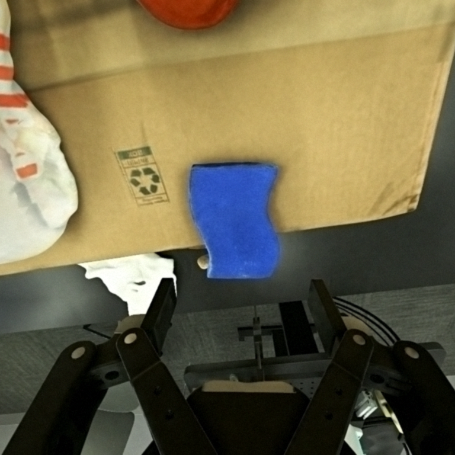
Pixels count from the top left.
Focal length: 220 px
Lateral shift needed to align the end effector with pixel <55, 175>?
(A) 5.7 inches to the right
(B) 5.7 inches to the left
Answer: (B)
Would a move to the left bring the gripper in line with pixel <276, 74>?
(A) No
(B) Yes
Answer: (A)
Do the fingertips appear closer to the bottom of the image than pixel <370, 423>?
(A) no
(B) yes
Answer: (A)
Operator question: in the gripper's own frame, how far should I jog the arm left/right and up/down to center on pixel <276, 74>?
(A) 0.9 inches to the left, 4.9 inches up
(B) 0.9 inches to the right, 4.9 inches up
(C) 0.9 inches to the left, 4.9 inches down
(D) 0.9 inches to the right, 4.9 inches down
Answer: (B)
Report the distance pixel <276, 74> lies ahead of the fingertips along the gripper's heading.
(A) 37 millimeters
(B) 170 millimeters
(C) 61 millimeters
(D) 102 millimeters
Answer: (C)
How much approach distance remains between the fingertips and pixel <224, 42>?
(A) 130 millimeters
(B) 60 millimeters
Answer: (B)
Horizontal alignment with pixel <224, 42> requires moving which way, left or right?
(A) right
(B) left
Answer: (B)
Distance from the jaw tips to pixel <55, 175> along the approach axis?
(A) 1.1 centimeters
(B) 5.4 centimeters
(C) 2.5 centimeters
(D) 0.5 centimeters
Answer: (B)
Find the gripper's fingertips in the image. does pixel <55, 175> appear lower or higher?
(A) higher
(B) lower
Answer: (A)
